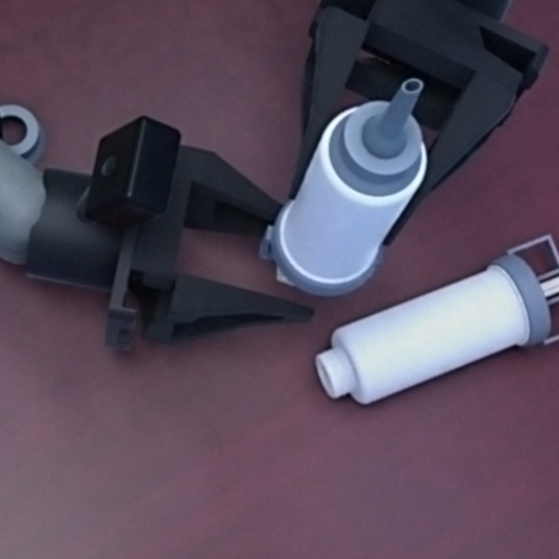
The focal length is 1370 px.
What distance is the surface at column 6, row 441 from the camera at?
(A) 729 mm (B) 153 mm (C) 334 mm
A
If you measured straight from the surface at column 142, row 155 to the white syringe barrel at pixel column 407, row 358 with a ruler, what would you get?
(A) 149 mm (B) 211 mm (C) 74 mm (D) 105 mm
B
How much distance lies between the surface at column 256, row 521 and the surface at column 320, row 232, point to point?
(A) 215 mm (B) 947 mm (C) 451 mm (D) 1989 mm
A
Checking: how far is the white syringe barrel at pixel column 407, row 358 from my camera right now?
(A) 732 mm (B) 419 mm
A
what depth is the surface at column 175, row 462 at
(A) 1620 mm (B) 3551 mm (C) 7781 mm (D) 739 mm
D
